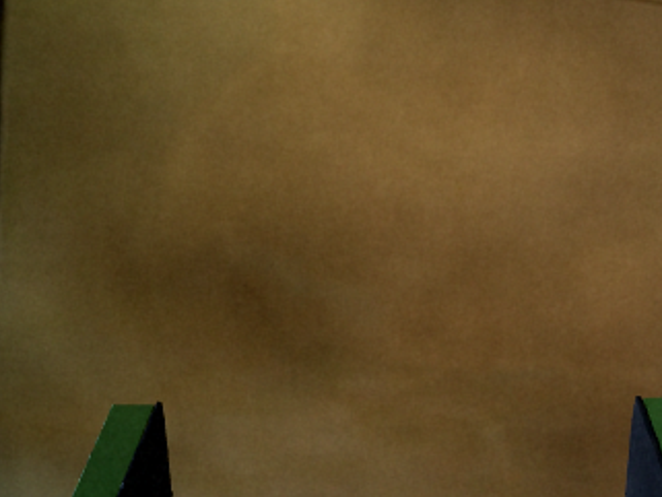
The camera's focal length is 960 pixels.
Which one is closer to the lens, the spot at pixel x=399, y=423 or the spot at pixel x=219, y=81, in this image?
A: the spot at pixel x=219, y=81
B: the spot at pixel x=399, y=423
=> A
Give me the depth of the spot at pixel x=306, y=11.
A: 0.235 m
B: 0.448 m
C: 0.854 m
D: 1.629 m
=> B
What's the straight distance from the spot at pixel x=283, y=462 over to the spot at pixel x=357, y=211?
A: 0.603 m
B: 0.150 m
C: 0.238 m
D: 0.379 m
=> B
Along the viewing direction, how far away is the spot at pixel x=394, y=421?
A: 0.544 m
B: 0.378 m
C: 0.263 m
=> A
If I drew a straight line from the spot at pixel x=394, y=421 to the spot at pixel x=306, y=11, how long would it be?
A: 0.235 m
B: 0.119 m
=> A
